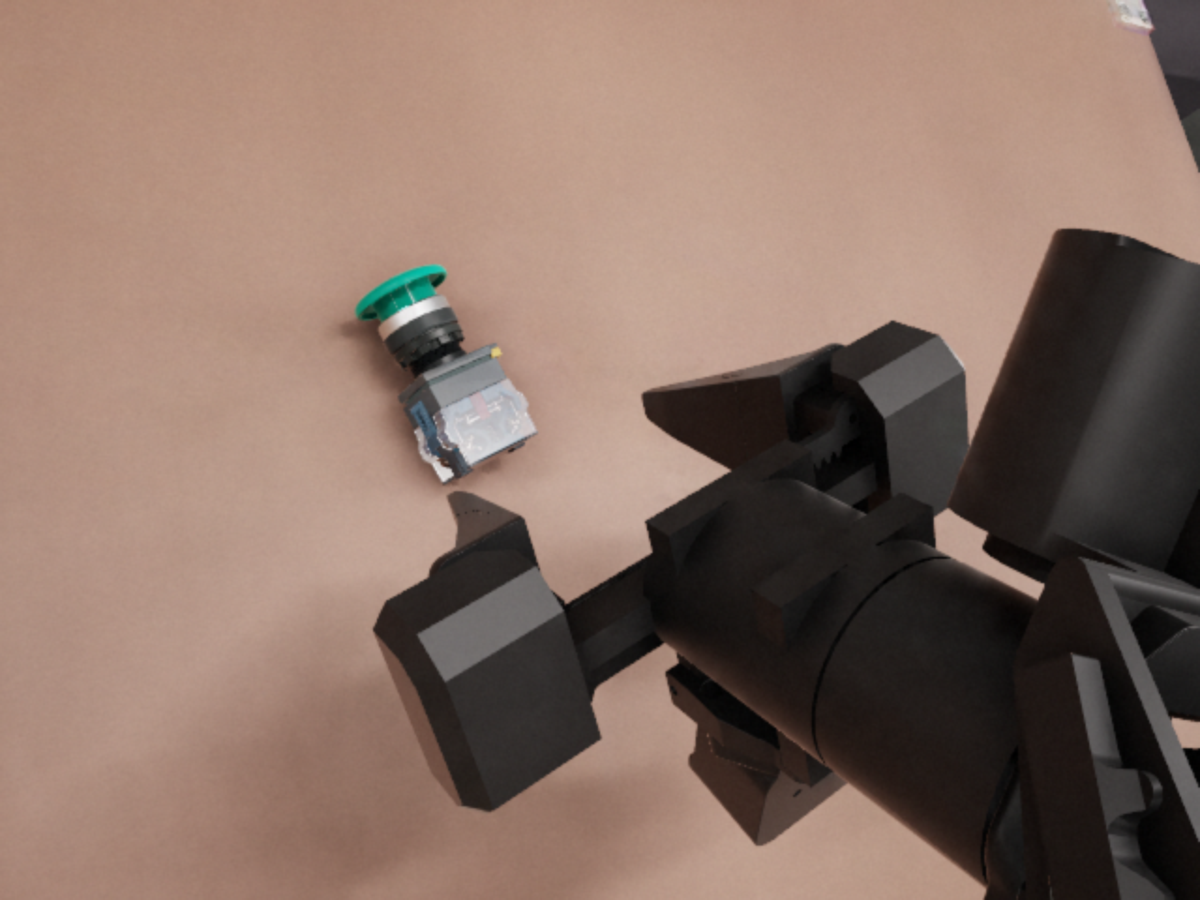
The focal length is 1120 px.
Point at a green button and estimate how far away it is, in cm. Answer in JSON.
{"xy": [477, 417], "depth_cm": 41.9}
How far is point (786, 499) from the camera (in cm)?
27.8
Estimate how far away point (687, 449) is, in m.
0.497
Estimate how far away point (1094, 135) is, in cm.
73.2
